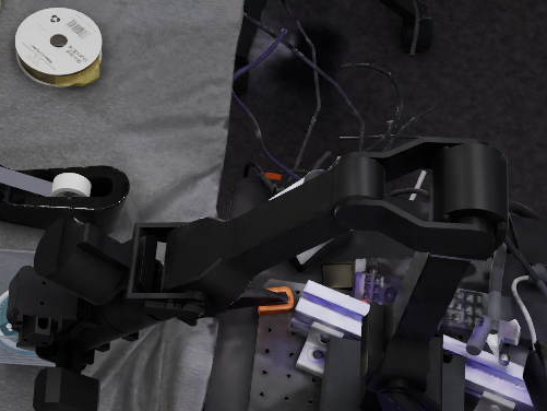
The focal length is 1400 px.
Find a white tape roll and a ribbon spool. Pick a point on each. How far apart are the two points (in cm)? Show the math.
White tape roll: pixel (76, 186), depth ≈ 147.6 cm
Ribbon spool: pixel (78, 67), depth ≈ 160.2 cm
Difference in the image plane ≈ 15.1 cm
Depth difference = 160.2 - 147.6 = 12.6 cm
Total distance = sqrt(difference in the image plane^2 + depth difference^2) = sqrt(15.1^2 + 12.6^2) = 19.7 cm
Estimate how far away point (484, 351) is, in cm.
144.0
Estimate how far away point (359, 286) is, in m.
1.490
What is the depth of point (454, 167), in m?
1.052
